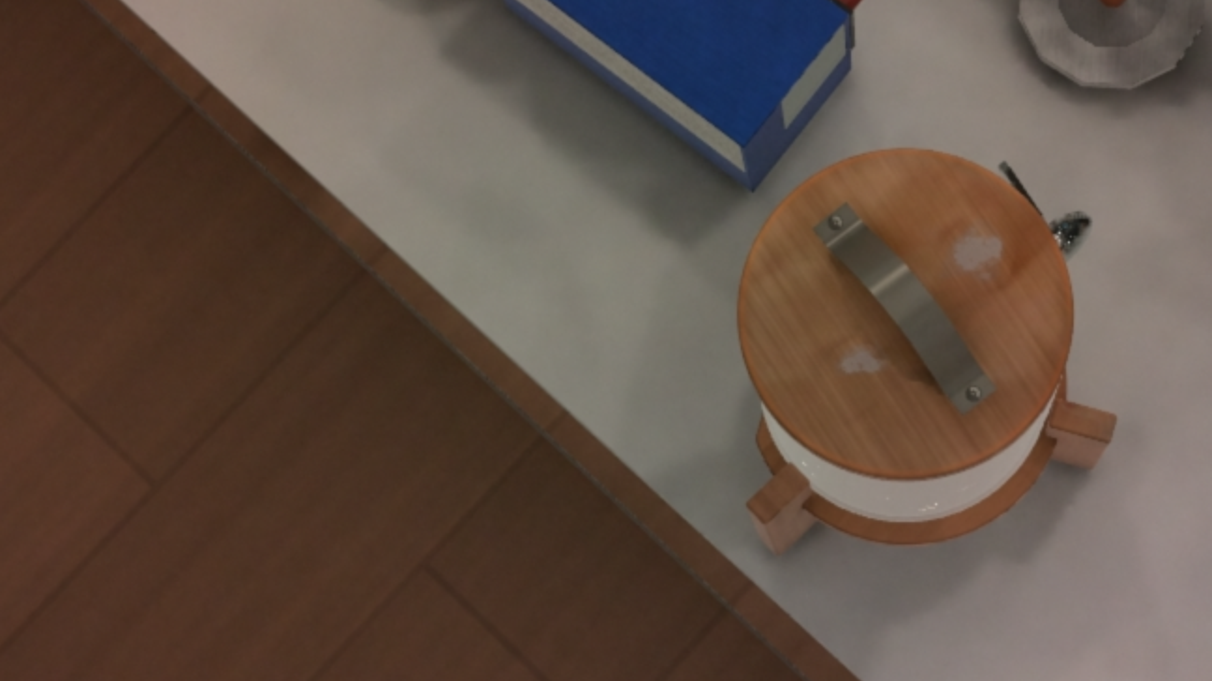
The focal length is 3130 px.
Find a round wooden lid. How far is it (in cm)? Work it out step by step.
Location: (923, 322)
Opposite edges: (737, 314), (1073, 314)
Size in pixels = 1073 - 737 = 336 px
True size: about 15.1 cm
Distance from the camera = focal length * true size / size in pixels = 3130 * 15.1 / 336 = 140.7 cm
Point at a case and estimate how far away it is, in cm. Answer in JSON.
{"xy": [706, 66], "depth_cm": 164.5}
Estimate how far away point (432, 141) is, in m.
1.771
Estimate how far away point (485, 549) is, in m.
2.477
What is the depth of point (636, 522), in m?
2.440
